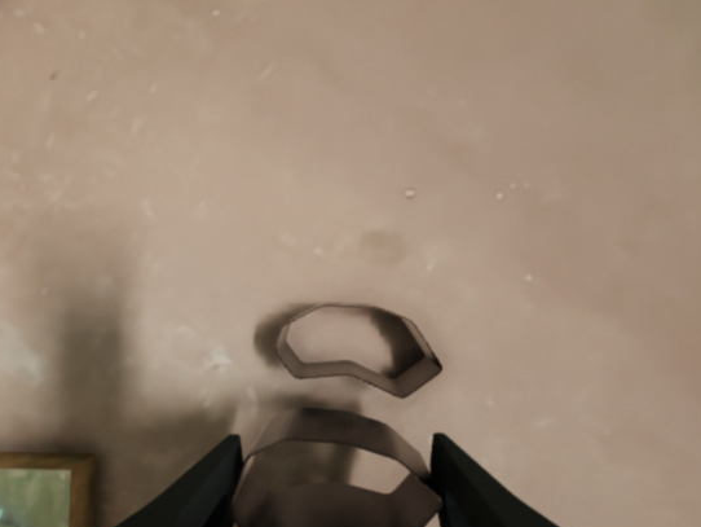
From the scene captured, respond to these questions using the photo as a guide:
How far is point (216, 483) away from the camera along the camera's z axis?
0.081 metres

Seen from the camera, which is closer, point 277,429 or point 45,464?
point 277,429

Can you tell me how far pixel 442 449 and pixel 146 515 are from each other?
0.068 meters

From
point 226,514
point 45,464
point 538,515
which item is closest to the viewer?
point 538,515

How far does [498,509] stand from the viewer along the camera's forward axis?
0.066 metres

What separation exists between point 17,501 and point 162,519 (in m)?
0.114

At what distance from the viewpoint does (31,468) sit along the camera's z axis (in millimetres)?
126

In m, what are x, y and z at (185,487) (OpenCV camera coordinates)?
(-0.034, 0.046, 0.072)

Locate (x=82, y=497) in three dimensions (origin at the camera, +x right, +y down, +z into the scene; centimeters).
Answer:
(-10.2, 8.9, 13.1)

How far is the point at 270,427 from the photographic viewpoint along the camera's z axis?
104 millimetres

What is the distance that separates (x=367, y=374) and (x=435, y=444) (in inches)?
1.45

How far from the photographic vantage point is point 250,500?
10.0 cm

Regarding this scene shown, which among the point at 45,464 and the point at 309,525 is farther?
the point at 45,464

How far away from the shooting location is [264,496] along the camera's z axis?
0.108 m

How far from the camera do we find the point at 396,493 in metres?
0.111

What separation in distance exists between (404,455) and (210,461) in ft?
0.168

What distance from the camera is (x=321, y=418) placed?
0.346ft
